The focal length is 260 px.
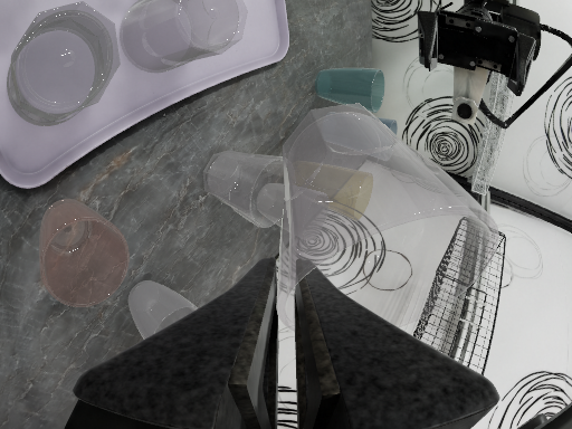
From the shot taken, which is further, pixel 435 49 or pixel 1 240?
pixel 435 49

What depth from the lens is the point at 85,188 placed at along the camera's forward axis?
0.195 meters

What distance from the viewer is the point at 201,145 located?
0.297m

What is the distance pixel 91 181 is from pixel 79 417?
0.246 metres

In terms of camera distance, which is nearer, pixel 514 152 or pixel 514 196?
pixel 514 152

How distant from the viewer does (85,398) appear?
0.77 inches

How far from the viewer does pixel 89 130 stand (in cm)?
17.9

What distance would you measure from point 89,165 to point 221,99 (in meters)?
0.173

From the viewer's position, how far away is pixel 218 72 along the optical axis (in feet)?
0.889

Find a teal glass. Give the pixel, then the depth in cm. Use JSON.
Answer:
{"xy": [356, 84], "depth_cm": 38.8}

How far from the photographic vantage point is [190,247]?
0.336 meters

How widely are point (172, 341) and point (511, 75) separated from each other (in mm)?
346

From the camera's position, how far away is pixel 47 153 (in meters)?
0.152

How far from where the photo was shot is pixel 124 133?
0.212 m

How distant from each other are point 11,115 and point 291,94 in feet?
1.249

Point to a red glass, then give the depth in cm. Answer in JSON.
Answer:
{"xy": [77, 258], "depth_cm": 18.9}

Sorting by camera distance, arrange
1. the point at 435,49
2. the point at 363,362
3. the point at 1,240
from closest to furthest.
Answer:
the point at 363,362
the point at 1,240
the point at 435,49

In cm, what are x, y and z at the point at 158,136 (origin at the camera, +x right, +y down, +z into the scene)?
(-13.3, -8.1, 24.5)

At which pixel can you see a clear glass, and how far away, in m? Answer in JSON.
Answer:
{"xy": [45, 79], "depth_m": 0.082}

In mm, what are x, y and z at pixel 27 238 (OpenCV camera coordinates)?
(-231, 21, 154)
